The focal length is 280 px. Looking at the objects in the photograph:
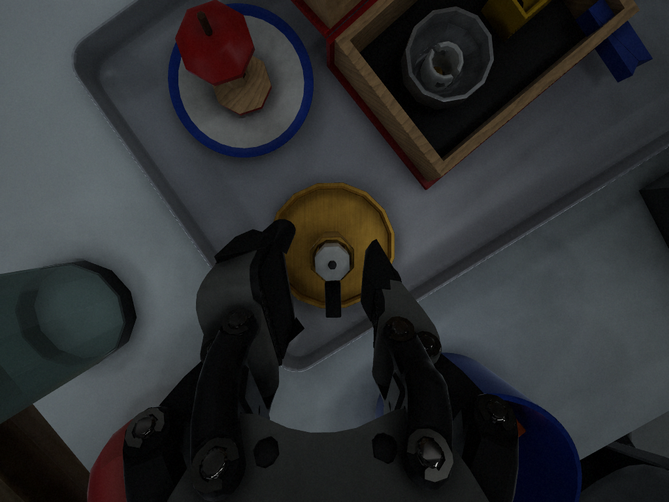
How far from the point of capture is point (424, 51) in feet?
0.619

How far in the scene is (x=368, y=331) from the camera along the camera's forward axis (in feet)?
0.649

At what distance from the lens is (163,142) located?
20.4 centimetres

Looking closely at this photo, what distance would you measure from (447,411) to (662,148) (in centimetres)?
25.4

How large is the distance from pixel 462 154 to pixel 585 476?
0.691 meters

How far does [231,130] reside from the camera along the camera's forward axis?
19.6 centimetres

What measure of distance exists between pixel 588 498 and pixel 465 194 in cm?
33.5

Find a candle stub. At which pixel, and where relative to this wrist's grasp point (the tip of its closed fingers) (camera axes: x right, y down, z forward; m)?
[332, 262], offset (0.001, 0.003, -0.012)

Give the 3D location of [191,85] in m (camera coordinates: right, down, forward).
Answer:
(-0.099, -0.114, 0.191)

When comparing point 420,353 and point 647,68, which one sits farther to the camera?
point 647,68

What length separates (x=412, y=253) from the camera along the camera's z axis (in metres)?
0.217

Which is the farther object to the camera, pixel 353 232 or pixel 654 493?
pixel 654 493

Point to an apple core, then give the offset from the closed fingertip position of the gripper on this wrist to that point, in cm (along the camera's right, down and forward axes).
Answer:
[229,65], offset (-5.2, -9.8, 0.9)

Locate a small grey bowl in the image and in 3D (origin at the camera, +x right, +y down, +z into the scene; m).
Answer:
[438,30], at (0.068, -0.145, 0.182)

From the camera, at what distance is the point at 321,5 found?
15.6cm

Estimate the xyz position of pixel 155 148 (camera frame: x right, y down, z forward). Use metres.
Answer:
(-0.131, -0.075, 0.203)

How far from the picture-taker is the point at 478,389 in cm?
8.3

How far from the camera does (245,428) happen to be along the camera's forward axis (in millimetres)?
64

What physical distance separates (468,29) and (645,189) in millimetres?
183

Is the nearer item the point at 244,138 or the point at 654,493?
the point at 244,138
